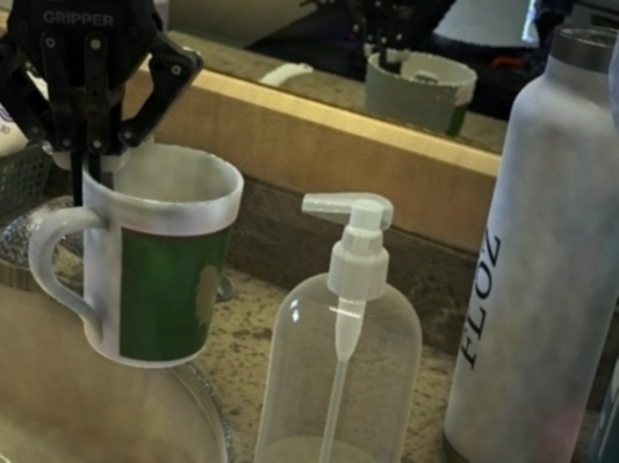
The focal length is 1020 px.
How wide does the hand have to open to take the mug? 11.1 cm
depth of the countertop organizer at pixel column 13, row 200 82.4 cm
